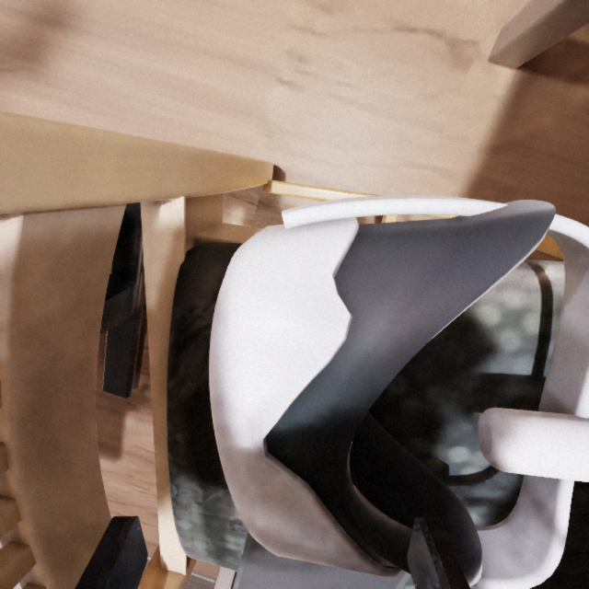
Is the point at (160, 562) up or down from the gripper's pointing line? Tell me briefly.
Move down.
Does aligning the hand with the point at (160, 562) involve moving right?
nope
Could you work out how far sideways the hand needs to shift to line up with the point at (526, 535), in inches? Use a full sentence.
The lateral shift required before the jaws line up with the point at (526, 535) is 5 inches to the right.
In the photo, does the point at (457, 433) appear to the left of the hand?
nope
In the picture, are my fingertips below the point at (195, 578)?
Nope.
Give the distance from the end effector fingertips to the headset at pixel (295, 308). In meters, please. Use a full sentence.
The gap from the gripper tips to the headset at pixel (295, 308) is around 0.07 meters.
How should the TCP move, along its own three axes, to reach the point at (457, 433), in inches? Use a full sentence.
The gripper should go 5 inches to the right, 2 inches down and 3 inches forward.
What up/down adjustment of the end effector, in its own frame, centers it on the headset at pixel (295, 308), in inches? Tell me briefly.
Move 3 inches up.
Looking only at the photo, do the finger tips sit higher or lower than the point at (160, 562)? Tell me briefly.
The finger tips are higher in the photo.
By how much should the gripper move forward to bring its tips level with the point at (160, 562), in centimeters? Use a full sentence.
The approach-axis offset between the TCP and the point at (160, 562) is 15 centimeters.
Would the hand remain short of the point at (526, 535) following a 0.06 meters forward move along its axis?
nope
